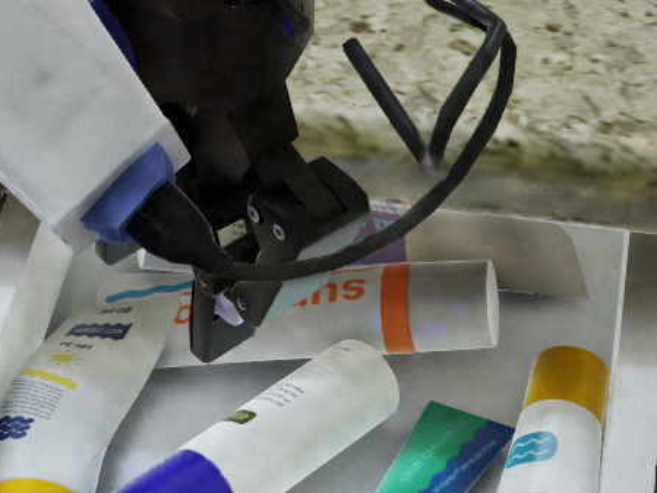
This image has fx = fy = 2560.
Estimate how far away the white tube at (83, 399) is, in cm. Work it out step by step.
Physical size ≈ 4.3 cm
Edge pixels: (16, 370), (124, 417)
Size in pixels = √((124 - 16)² + (417 - 370)²) = 118 px
Depth = focal length × physical size / size in pixels = 2560 × 4.3 / 118 = 93.3 cm
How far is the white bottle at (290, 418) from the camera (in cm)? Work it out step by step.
Physical size ≈ 3.3 cm
Edge pixels: (269, 388), (323, 463)
Size in pixels = √((323 - 269)² + (463 - 388)²) = 92 px
Depth = focal length × physical size / size in pixels = 2560 × 3.3 / 92 = 91.8 cm
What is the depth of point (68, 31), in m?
0.624
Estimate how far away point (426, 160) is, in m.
0.618
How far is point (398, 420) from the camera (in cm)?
93.8
